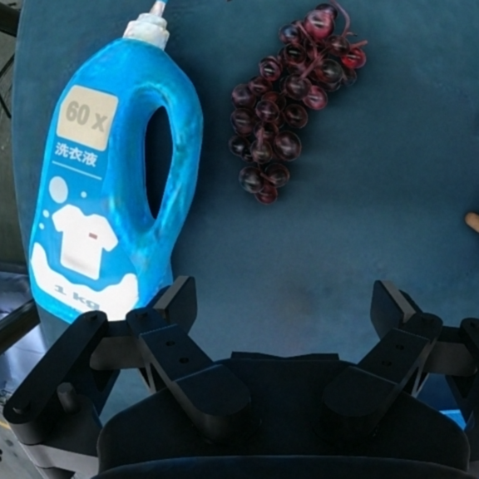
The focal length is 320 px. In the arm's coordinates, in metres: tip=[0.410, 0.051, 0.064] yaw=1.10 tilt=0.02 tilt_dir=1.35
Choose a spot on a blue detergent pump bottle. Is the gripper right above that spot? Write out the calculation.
Blue detergent pump bottle: at (86, 197)
Going straight down, the gripper lands at: (280, 235)
Error right in the picture ≈ -0.131 m
Error up in the picture ≈ 0.042 m
Picture right, in the arm's axes = (cos(yaw), sin(yaw)) = (cos(1.10), sin(1.10)) = (0.454, 0.891)
Picture up, in the arm's axes = (-sin(yaw), cos(yaw)) = (-0.891, 0.454)
Move = error right × picture right + error up × picture up = -0.131 × (0.454, 0.891) + 0.042 × (-0.891, 0.454) = (-0.097, -0.098) m
New position = tip + move = (0.410, 0.051) + (-0.097, -0.098) = (0.313, -0.047) m
Distance to move = √((-0.097)² + (-0.098)²) = 0.138 m
Lined up (within 0.02 m)? 0.138 ≥ 0.02, so no
